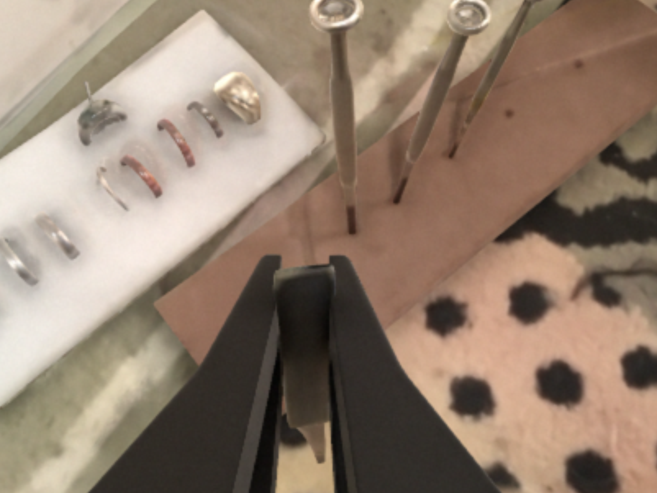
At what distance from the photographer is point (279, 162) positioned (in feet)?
0.893

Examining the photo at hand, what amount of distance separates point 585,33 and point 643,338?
128mm

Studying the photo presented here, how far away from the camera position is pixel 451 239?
251 mm

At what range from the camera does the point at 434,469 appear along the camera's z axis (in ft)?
0.224

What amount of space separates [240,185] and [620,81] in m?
0.159

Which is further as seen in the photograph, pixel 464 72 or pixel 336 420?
pixel 464 72

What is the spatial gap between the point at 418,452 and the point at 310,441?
102 mm

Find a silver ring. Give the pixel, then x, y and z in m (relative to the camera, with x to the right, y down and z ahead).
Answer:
[110, 107], at (-0.084, -0.053, 0.263)

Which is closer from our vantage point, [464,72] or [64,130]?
[64,130]

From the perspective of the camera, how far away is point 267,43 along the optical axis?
308 mm

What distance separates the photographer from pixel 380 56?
30.6cm

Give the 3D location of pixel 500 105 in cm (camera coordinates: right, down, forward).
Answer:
(6.8, -5.6, 27.5)

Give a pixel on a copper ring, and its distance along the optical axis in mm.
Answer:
(144, 177), 256 mm

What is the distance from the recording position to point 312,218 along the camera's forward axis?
0.255 m

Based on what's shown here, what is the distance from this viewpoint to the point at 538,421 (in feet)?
0.782

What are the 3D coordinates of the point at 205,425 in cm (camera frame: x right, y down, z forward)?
(-1.3, 1.9, 7.4)

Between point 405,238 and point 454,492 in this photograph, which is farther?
point 405,238

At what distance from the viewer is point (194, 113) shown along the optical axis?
0.278m

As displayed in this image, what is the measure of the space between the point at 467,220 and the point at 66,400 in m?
0.158
